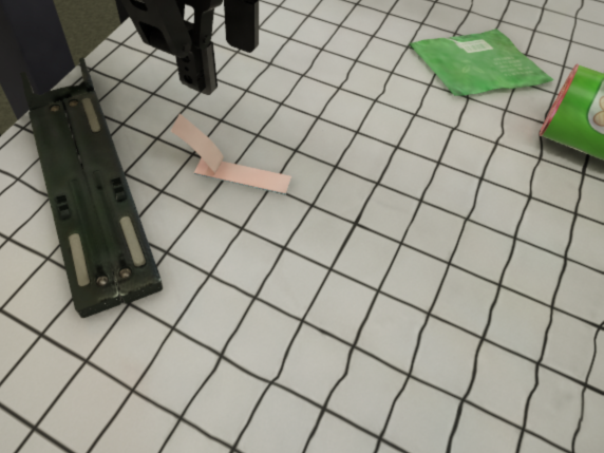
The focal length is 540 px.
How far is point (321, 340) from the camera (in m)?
0.36
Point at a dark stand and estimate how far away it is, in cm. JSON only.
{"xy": [92, 193], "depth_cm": 42.3}
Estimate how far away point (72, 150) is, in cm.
45.2
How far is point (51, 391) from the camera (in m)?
0.34
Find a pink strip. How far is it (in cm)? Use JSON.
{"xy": [182, 131], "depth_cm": 42.8}
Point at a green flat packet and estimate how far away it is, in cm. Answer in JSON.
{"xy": [450, 55], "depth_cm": 54.8}
